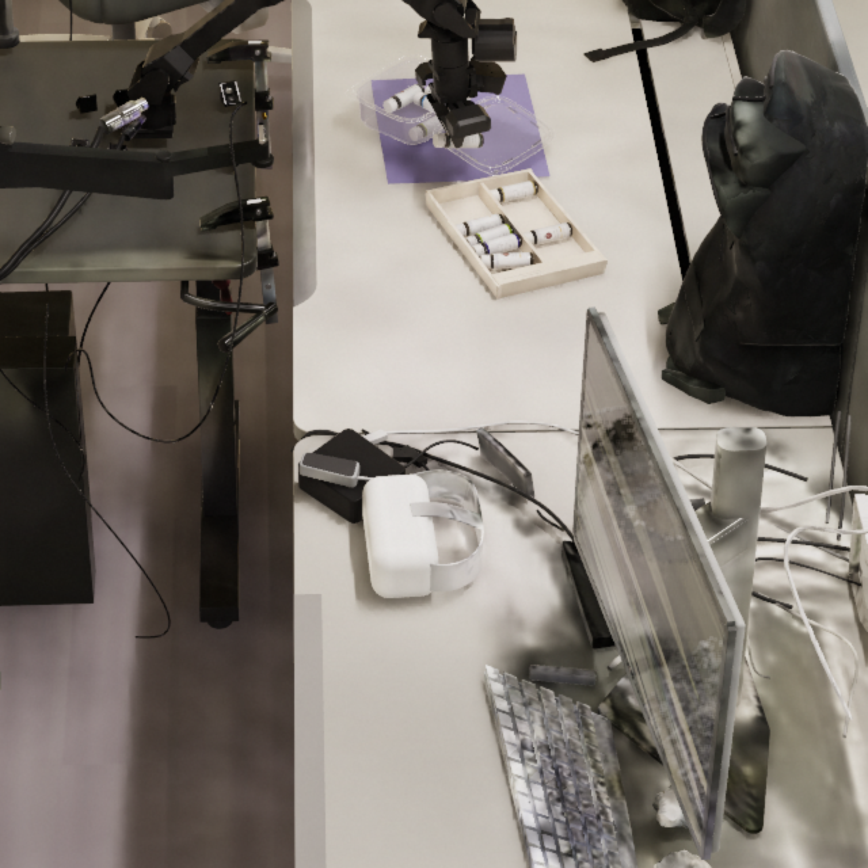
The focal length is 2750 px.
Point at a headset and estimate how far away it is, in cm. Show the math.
Position in the image: (414, 547)
Edge pixels: (366, 540), (483, 526)
Size in pixels = sqrt((483 - 366)^2 + (540 - 526)^2) = 118 px
Physical size: about 15.9 cm
Distance from the camera = focal length * physical size / size in pixels = 2750 * 15.9 / 118 = 370.6 cm
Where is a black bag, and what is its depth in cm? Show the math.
Position in the image: (799, 231)
Edge pixels: (740, 401), (790, 50)
Size in pixels = sqrt((790 - 740)^2 + (401 - 50)^2) = 355 px
Physical size: about 49.9 cm
Distance from the camera = focal length * physical size / size in pixels = 2750 * 49.9 / 355 = 386.5 cm
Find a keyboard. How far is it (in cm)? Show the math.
Position in the image: (593, 826)
Edge pixels: (508, 779), (617, 752)
Size in pixels = sqrt((617 - 508)^2 + (779 - 752)^2) = 112 px
Physical size: about 14.0 cm
Distance from the camera = focal length * physical size / size in pixels = 2750 * 14.0 / 112 = 343.8 cm
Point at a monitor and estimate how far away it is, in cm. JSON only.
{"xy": [691, 707], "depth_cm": 304.4}
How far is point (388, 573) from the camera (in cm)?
354.0
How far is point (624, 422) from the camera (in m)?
3.209
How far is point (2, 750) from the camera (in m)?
4.372
